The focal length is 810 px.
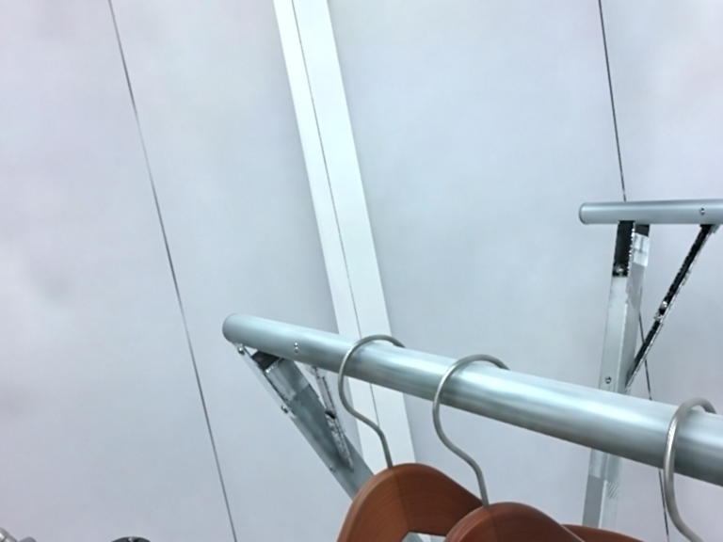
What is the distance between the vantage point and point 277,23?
113.2 centimetres

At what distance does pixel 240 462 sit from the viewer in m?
1.44

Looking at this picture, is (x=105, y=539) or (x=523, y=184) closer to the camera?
(x=523, y=184)

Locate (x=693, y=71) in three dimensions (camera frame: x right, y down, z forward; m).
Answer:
(0.421, -0.254, 1.023)

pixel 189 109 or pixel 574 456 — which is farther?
pixel 189 109

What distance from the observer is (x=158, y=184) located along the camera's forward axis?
1.40m

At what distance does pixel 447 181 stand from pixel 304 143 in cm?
21.1

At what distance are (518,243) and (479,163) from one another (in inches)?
5.07

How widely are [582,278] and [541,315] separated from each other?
80 millimetres

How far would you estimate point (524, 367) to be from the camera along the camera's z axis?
119.1cm

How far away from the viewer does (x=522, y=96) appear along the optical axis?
3.714ft

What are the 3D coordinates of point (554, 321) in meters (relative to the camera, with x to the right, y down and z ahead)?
(0.284, 0.074, 1.182)

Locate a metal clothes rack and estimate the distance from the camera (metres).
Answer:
[517, 403], 0.378 metres

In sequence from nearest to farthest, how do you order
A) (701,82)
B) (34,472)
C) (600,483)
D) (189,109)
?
(600,483), (701,82), (189,109), (34,472)

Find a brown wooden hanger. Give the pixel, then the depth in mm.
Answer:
(669, 494), 295 mm

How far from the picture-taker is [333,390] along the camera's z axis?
1241mm

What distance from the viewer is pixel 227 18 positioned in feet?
3.91

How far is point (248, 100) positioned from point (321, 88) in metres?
0.14

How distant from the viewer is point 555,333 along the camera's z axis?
3.888 ft
